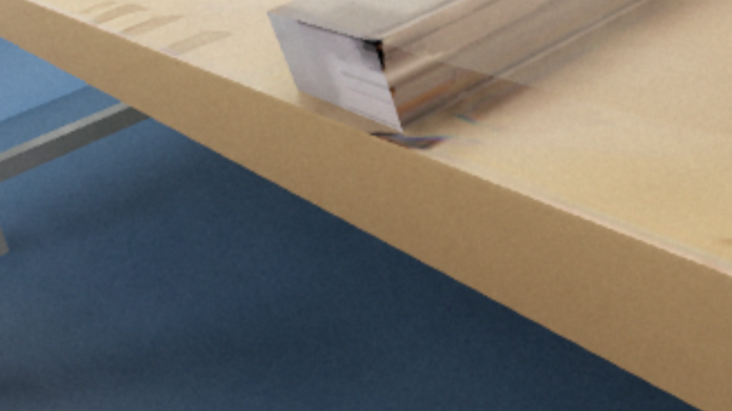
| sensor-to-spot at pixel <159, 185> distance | 178 centimetres |
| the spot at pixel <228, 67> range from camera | 22 centimetres |
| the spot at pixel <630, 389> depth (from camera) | 115 centimetres |
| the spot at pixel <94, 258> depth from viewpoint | 156 centimetres |
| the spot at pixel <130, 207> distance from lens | 172 centimetres |
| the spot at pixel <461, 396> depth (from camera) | 117 centimetres |
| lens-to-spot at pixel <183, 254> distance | 154 centimetres |
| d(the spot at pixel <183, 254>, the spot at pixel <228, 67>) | 136 centimetres |
